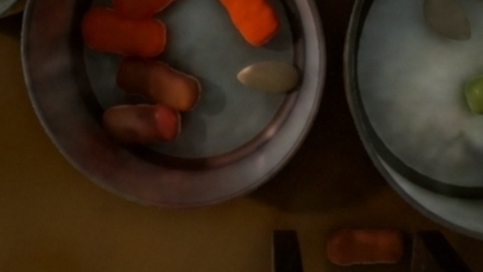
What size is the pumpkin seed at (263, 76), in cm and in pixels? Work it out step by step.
True span ≈ 1.8 cm
Edges: (237, 76), (299, 76)
Span in the image = 299 - 237 = 62 px
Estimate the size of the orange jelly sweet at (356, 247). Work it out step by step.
True span ≈ 2.4 cm
Edges: (327, 247), (402, 247)
Span in the image = 402 - 327 = 75 px
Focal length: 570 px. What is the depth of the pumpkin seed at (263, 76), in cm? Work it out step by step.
Distance = focal length · true span / span in the image = 570 · 1.8 / 62 = 16.5 cm
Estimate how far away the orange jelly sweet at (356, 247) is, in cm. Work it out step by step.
Distance = focal length · true span / span in the image = 570 · 2.4 / 75 = 18.2 cm
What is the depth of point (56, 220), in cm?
18.3
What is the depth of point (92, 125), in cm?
16.5
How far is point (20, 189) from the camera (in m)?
0.18
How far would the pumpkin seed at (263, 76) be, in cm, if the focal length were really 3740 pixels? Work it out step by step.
Distance = focal length · true span / span in the image = 3740 · 1.8 / 62 = 108.6 cm
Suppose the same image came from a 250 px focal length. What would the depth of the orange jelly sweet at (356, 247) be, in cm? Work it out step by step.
Distance = focal length · true span / span in the image = 250 · 2.4 / 75 = 8.0 cm
